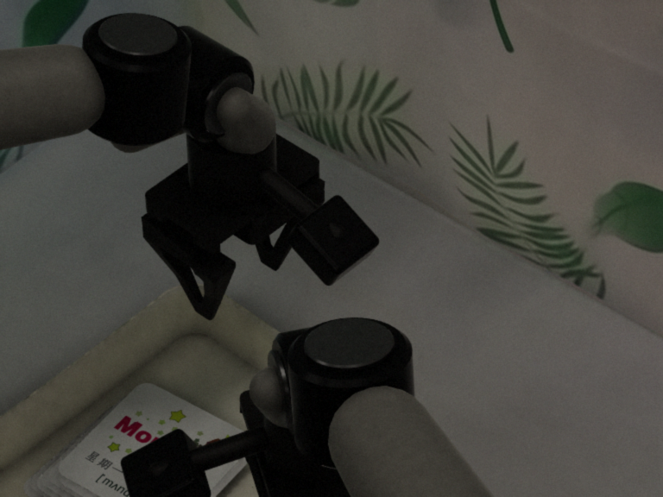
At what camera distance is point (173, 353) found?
1.739 metres

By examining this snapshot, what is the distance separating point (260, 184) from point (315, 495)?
245 millimetres

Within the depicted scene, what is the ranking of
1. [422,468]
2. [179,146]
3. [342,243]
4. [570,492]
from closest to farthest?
[422,468]
[342,243]
[570,492]
[179,146]

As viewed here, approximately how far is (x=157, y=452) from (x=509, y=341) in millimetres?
417

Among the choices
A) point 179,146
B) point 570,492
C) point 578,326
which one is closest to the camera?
point 570,492

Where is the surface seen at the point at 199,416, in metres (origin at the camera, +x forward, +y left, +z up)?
(1.676, 0.090, -0.114)

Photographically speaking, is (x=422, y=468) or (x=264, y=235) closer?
(x=422, y=468)

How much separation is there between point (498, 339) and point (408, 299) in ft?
0.245

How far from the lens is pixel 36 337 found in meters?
1.757

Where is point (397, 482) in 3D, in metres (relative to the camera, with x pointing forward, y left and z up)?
(1.156, -0.031, -0.110)

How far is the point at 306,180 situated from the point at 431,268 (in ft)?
0.759

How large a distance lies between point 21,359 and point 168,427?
0.139 m

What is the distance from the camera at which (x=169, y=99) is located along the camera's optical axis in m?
1.436

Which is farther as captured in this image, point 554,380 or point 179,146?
point 179,146

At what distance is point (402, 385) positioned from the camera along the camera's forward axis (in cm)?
124.3

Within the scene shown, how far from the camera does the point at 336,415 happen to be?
1.225 meters

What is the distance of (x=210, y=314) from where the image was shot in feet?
5.339

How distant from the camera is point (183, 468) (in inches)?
54.50

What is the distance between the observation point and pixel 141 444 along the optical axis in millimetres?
1659

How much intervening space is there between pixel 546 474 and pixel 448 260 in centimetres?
21.4

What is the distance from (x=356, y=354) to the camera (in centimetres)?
124.1

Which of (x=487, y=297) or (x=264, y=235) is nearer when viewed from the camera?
(x=264, y=235)

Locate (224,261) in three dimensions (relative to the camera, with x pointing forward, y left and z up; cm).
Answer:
(157.3, 6.8, -0.9)
